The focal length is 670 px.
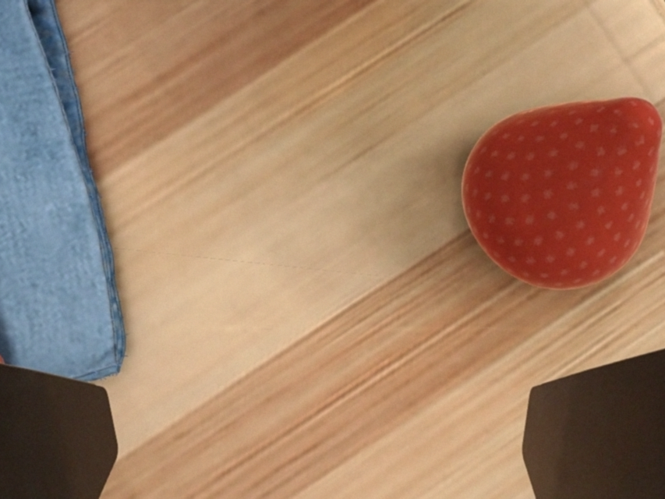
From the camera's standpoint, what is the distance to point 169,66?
170mm

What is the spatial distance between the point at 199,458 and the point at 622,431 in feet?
0.413

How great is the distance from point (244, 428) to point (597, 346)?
9.0cm

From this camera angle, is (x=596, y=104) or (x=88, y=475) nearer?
(x=88, y=475)

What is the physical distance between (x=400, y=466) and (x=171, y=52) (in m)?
0.118

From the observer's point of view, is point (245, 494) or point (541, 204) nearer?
point (541, 204)

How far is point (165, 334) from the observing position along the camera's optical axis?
0.548 ft

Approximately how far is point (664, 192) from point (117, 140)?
13.8 centimetres

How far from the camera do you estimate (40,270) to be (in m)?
0.161

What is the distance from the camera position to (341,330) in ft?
0.545

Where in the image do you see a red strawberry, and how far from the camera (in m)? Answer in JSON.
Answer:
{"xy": [563, 185], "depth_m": 0.128}

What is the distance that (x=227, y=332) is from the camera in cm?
16.7

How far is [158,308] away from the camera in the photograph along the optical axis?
16.7 centimetres

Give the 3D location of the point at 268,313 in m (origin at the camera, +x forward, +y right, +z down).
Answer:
(0.167, -0.016, 0.016)

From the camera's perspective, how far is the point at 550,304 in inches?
6.51

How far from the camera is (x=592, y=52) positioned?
16.8cm

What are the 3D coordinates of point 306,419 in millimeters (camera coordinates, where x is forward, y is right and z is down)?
(165, -6, 42)

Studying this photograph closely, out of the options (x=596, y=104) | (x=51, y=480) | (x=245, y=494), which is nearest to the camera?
(x=51, y=480)
